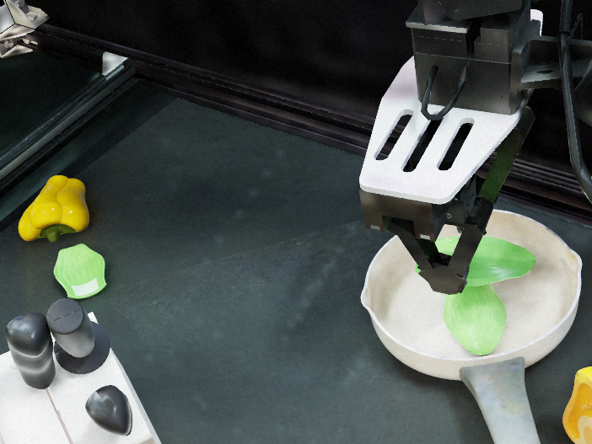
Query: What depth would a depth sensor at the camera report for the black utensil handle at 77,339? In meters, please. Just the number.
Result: 0.405
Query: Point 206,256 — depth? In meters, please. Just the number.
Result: 0.671
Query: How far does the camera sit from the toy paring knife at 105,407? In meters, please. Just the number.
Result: 0.386
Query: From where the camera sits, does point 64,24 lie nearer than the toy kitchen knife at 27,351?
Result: No.
